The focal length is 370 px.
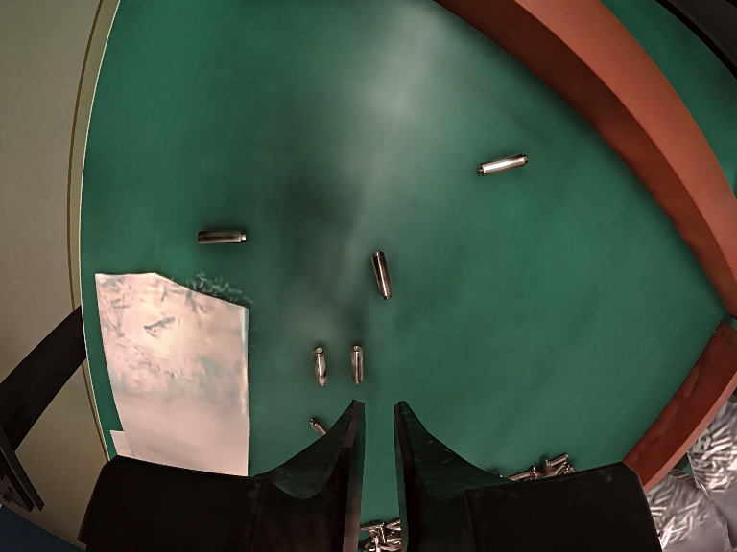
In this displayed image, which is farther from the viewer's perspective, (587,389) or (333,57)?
(587,389)

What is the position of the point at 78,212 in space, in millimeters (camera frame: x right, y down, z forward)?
(-850, -187, 821)

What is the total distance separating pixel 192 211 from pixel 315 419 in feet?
0.407

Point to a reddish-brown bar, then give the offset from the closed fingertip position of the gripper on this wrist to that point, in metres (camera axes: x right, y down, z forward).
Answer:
(674, 431), offset (0.249, 0.081, 0.071)

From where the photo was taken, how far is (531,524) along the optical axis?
0.026 m

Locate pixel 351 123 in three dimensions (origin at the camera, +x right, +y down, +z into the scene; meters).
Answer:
(-0.006, -0.058, 0.130)

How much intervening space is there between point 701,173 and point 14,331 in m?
1.811

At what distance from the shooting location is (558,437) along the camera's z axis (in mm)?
218

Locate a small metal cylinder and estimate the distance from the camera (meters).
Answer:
(380, 274), 0.150 meters

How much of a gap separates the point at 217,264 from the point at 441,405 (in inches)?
5.47

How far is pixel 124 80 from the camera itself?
0.369 ft

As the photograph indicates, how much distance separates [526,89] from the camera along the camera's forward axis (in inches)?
4.97

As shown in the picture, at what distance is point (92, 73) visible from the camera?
2.194 feet

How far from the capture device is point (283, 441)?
0.648ft

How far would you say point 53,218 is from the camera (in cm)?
81.7

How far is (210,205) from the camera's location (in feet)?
0.455

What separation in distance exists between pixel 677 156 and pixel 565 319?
0.102 m

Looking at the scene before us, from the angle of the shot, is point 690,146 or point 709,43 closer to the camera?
point 709,43

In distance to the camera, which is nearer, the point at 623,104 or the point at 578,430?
the point at 623,104

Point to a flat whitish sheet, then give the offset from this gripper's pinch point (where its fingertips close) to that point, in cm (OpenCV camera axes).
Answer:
[170,401], offset (-11.6, 2.3, 4.2)
